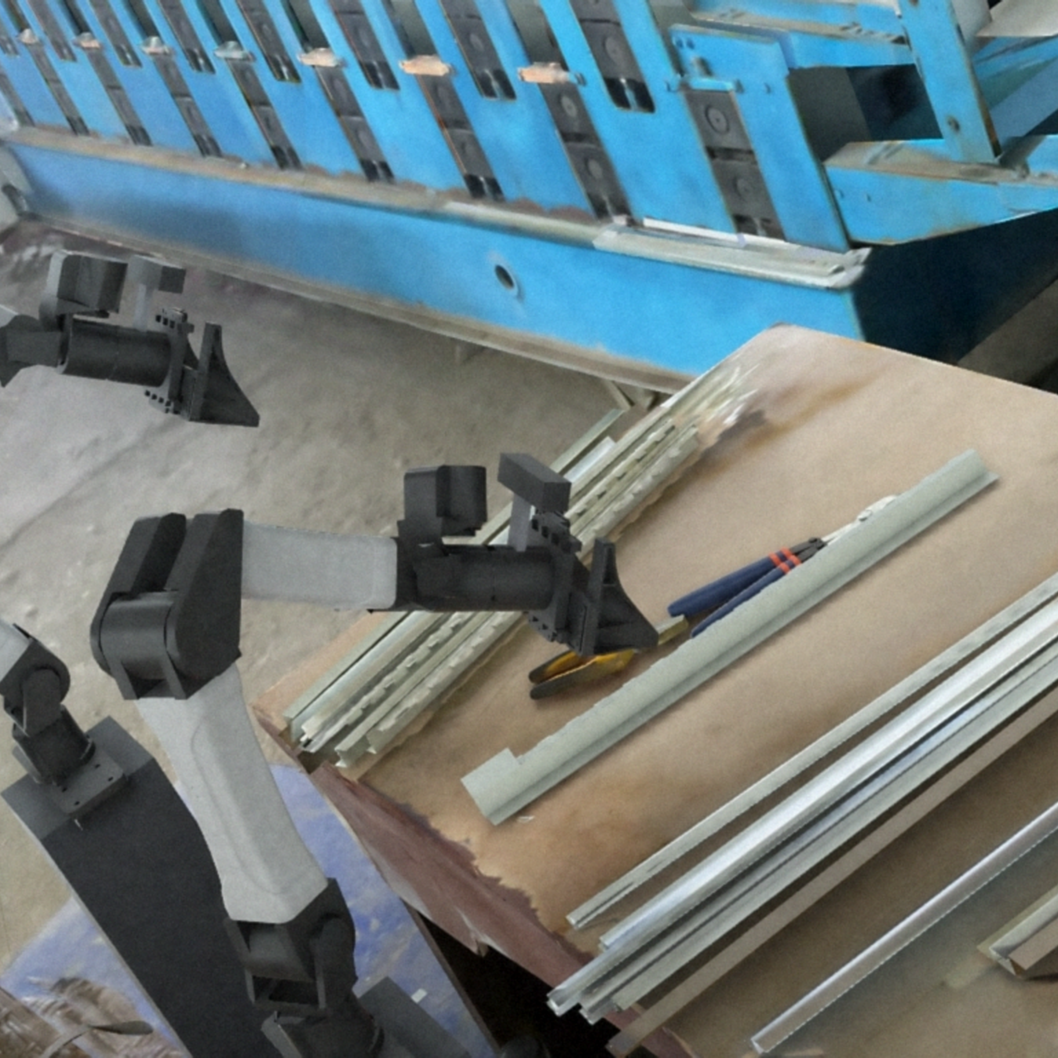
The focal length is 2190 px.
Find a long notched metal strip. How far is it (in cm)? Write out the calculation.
Location: (853, 554)
Endpoints: (476, 803), (979, 455)
Apparent size = √((979 − 476)² + (803 − 455)²) = 612 px
Real size ≈ 56.3 cm
Depth = focal length × real size / apparent size = 2190 × 56.3 / 612 = 201.5 cm
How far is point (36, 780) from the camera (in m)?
2.250
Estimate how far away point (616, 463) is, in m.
2.277
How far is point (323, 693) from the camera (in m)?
2.189
